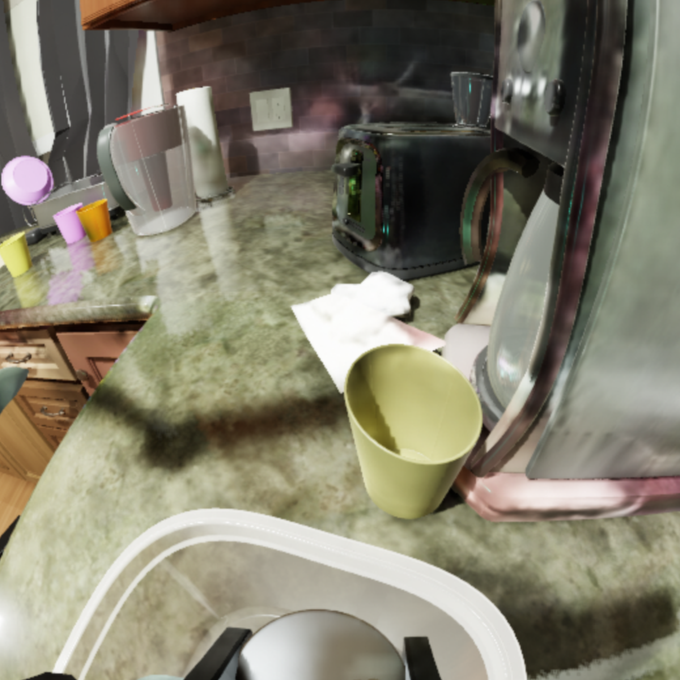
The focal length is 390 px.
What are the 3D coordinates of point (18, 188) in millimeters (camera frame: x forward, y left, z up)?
(801, 926, 473)

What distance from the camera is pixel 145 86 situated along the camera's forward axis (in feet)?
2.96

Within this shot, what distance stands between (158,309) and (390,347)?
14.28 inches

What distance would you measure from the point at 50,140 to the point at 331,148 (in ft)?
3.39

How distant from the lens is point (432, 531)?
224 mm

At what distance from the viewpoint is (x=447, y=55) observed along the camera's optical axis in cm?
79.3

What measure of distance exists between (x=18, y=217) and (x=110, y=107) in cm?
71.6

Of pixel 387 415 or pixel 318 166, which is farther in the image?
pixel 318 166

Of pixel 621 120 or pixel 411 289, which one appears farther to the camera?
pixel 411 289

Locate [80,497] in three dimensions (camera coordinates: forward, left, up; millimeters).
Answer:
(252, 219, -121)

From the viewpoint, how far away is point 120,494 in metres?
0.26

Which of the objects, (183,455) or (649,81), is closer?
(649,81)

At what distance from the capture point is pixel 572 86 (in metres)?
0.10

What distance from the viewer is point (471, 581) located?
0.633ft

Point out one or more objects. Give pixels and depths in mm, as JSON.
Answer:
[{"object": "water pitcher", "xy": [153, 181], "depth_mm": 654}, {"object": "orange cup", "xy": [101, 225], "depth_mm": 762}, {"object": "pink bowl", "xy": [32, 186], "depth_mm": 841}, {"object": "yellow cup", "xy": [426, 430], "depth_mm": 262}]

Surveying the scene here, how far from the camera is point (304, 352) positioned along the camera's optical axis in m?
0.38

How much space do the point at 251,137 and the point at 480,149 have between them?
0.80 m

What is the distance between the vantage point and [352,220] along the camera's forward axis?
0.51 meters
